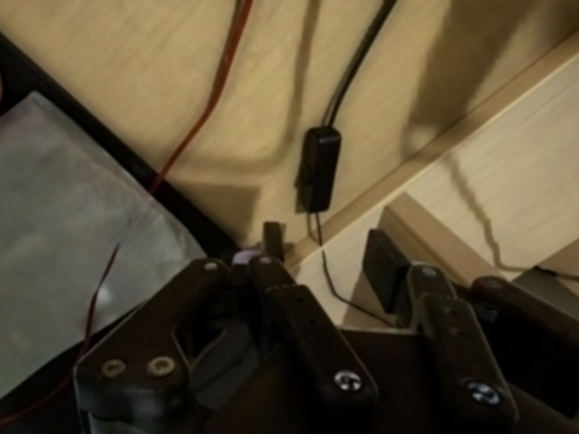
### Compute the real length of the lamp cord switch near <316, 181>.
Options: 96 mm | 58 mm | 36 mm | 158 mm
58 mm

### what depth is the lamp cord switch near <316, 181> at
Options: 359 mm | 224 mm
224 mm

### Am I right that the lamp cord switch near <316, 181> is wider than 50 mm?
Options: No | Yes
No

